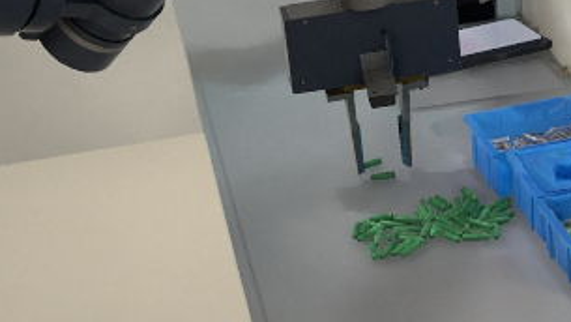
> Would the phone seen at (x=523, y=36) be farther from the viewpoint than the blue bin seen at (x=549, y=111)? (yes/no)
yes
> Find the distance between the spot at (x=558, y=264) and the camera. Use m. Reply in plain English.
The depth is 1.30 m.
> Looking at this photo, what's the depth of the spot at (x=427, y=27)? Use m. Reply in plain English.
1.42 m or so.
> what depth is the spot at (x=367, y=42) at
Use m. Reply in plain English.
It's roughly 1.42 m from the lens.
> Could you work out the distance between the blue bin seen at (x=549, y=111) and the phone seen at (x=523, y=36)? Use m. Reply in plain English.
My estimate is 0.26 m.
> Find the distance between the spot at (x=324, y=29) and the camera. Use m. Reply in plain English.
I'd say 1.41 m.
